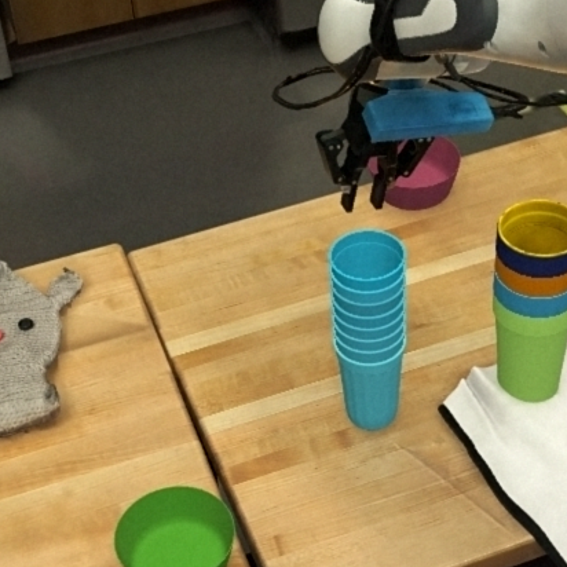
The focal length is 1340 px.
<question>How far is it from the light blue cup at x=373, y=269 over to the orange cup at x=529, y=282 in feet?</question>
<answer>0.5</answer>
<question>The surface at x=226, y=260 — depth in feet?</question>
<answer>5.5</answer>
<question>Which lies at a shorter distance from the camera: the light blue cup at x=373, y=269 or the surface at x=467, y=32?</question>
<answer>surface at x=467, y=32</answer>
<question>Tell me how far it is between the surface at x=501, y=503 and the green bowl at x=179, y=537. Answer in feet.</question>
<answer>1.1</answer>
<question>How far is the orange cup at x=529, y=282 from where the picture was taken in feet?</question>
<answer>4.3</answer>
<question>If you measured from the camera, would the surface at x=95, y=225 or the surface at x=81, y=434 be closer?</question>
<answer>surface at x=81, y=434</answer>
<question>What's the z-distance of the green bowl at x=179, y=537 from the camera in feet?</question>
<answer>4.5</answer>
